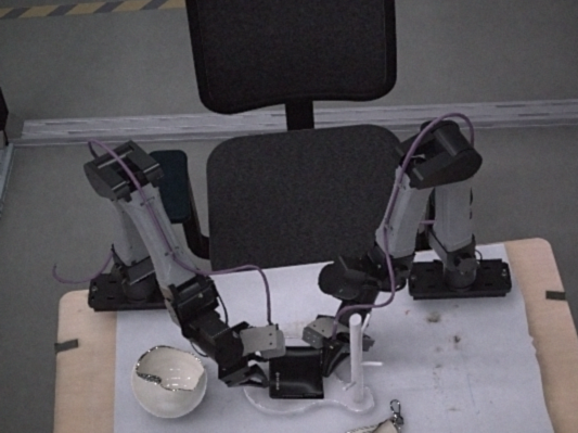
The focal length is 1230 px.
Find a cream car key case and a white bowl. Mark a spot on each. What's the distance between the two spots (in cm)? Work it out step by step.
Cream car key case: pixel (383, 428), depth ≈ 220.0 cm
White bowl: pixel (184, 383), depth ≈ 229.6 cm
Gap in the image plane ≈ 37.2 cm
Depth gap = 229.6 − 220.0 = 9.6 cm
Straight-line distance = √(gap in the image plane² + depth gap²) = √(37.2² + 9.6²) = 38.4 cm
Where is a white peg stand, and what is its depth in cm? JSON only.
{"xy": [346, 397], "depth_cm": 225.8}
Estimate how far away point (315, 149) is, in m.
2.97
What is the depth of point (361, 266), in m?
2.21
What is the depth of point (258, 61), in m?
2.88
